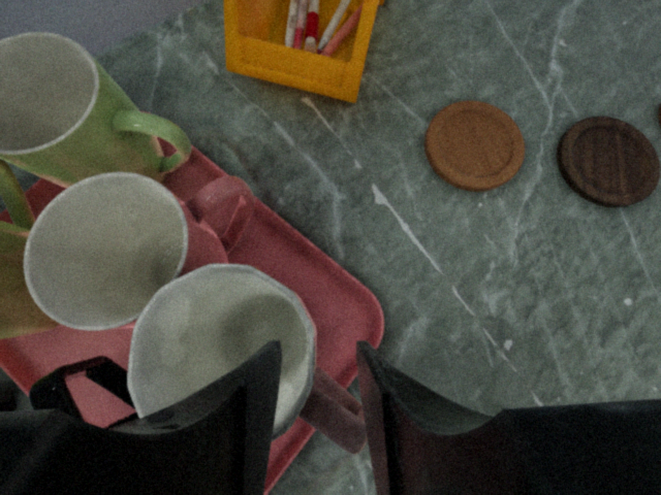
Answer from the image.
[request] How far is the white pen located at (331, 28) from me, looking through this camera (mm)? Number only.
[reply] 302
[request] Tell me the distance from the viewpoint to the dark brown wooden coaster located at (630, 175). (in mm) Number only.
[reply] 275
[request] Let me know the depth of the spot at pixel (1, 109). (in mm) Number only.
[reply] 195
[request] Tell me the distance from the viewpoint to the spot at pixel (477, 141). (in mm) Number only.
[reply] 280
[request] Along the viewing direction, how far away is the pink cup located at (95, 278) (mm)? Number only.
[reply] 191
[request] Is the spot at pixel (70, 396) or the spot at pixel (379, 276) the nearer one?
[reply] spot at pixel (70, 396)
